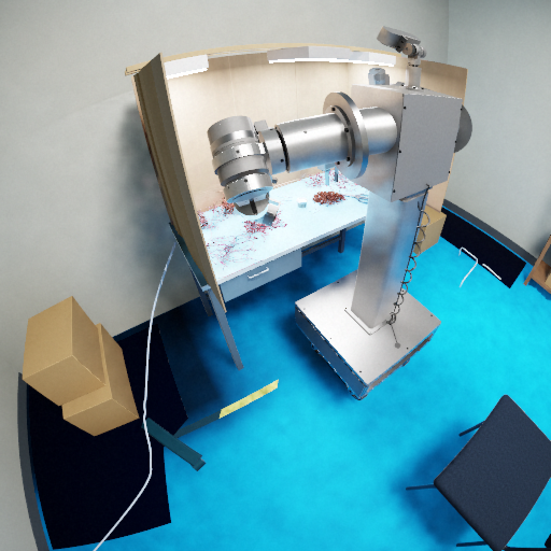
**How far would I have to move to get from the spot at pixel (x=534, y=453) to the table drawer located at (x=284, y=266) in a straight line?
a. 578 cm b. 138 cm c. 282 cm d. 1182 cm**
b

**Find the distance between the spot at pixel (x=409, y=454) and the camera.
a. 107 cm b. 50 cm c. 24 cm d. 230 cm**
a

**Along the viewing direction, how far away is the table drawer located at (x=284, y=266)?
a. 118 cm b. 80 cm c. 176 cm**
a

